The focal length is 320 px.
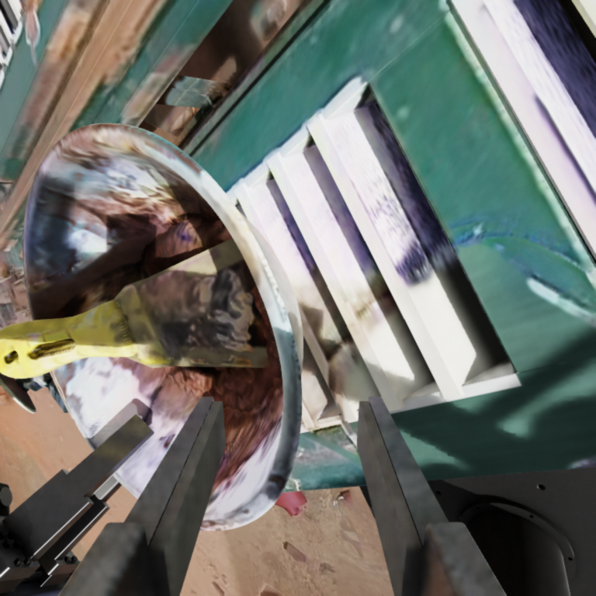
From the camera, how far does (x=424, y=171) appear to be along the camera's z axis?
0.20 m

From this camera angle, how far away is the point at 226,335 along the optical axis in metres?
0.20

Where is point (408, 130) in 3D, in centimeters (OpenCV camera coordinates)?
(6.9, -10.5, 20.3)

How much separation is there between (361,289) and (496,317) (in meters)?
0.09

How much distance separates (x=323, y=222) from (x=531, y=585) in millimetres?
663

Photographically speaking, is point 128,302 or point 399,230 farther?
point 399,230

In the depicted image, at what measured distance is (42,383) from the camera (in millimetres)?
516

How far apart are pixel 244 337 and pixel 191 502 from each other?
127 mm

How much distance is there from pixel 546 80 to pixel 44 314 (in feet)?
1.10

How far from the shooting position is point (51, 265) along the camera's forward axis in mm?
217

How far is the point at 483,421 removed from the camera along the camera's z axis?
21.1cm

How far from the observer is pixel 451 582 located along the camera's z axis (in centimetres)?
4.9

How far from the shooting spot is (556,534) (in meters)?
0.59

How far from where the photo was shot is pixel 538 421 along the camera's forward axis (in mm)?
194

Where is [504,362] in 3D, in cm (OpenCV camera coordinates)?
(13.9, 4.4, 21.7)

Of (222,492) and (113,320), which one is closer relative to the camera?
(222,492)

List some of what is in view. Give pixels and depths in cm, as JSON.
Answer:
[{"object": "yellow handled putty knife", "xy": [172, 327], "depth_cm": 20.4}, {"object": "shutter", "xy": [192, 25], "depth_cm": 39.5}]
